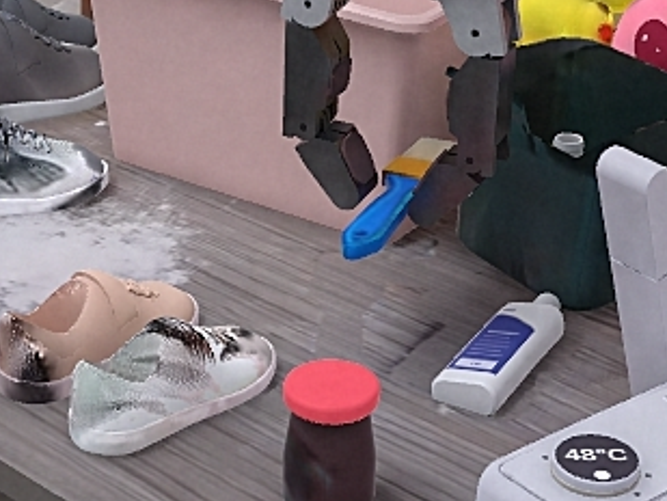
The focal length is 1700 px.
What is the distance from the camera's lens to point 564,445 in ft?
2.98

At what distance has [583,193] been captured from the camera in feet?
3.81

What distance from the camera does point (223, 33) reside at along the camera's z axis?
1282 millimetres

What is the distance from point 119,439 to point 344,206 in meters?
0.21

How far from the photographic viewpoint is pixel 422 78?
48.34 inches

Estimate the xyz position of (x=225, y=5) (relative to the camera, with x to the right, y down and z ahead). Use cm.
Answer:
(-7.9, -17.8, 126.9)

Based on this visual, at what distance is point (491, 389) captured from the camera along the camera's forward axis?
1074mm

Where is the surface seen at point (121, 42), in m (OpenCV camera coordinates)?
(-0.164, -0.160, 1.345)

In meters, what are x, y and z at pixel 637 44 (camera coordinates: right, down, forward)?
(0.231, -0.155, 1.301)

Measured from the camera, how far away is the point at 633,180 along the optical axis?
923 mm

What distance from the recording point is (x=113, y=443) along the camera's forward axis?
102.6cm

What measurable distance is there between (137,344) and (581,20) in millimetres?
526

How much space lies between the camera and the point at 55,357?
42.39 inches

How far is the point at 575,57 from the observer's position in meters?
1.30

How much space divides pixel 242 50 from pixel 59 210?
0.632ft
